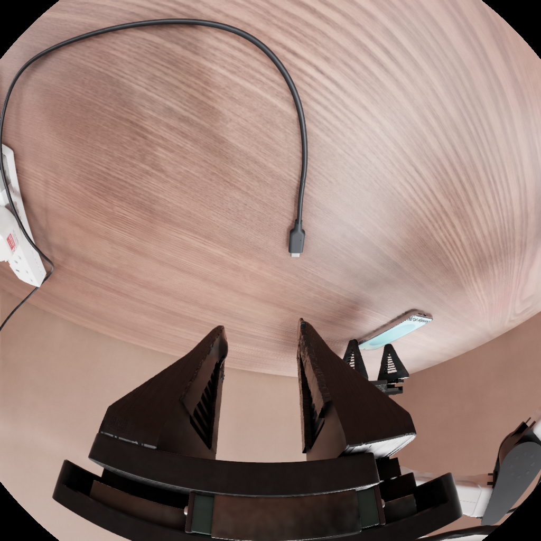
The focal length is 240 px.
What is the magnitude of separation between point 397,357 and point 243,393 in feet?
1.183

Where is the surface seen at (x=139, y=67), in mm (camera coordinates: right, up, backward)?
(-70, 108, -79)

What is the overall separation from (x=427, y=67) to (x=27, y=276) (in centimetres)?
43.7

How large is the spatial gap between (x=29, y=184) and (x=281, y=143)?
0.221 meters

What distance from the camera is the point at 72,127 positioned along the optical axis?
3.82 inches

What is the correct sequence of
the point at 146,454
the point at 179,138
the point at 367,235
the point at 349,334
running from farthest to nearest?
the point at 349,334
the point at 367,235
the point at 179,138
the point at 146,454

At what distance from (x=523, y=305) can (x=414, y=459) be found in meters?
0.688

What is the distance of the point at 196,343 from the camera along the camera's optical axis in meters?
0.399

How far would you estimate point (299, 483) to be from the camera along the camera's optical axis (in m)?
0.034

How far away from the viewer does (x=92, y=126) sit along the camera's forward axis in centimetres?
10.1

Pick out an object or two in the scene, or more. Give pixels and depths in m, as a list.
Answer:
- black charger cable (245, 36): 0.071 m
- cable plug (294, 240): 0.183 m
- phone (399, 330): 0.339 m

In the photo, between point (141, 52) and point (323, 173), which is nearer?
point (141, 52)

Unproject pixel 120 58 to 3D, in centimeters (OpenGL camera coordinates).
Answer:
(-8.1, 11.4, -7.1)

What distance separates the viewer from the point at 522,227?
6.24 inches

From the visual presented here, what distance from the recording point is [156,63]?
0.079 m

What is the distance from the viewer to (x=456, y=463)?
1.451 feet

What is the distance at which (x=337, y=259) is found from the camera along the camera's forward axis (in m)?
0.211

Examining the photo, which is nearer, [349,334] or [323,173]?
[323,173]
